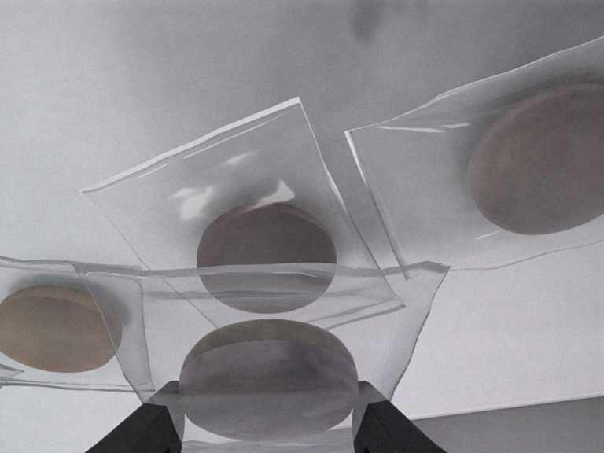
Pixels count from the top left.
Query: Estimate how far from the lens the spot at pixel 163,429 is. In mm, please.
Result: 90 millimeters
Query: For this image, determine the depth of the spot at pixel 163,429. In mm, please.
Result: 90 millimeters
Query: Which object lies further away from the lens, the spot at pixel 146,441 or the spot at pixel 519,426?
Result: the spot at pixel 519,426
